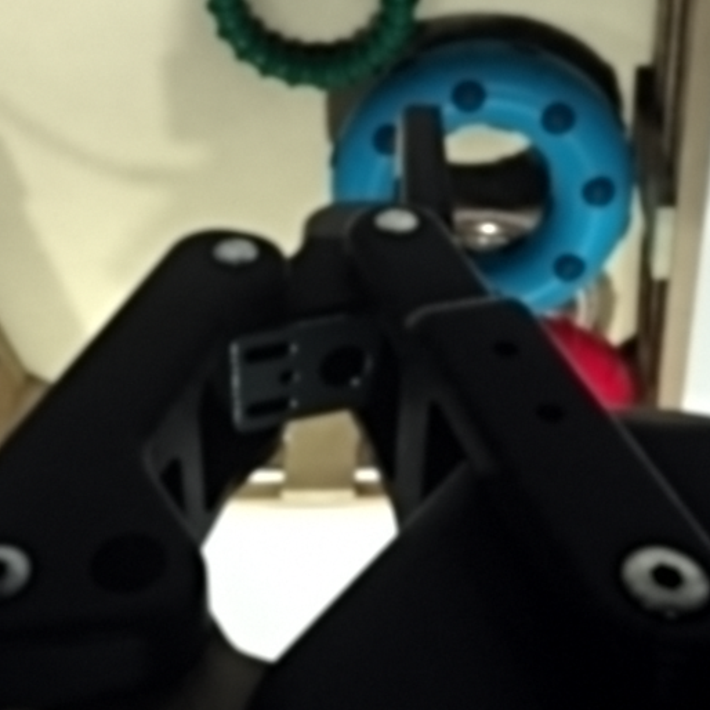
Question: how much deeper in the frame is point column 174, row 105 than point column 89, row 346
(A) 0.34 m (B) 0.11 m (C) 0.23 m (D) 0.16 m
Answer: C

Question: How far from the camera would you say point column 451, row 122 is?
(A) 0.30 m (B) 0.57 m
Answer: A

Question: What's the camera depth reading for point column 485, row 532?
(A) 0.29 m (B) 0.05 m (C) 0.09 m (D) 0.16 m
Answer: C

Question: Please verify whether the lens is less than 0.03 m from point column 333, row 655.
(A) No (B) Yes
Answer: A

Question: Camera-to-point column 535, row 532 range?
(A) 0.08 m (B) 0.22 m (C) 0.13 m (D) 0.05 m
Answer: A

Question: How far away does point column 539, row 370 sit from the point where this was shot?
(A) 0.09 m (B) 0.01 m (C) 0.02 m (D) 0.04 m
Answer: A

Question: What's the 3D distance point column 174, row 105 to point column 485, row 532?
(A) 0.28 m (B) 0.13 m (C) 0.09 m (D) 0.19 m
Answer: A

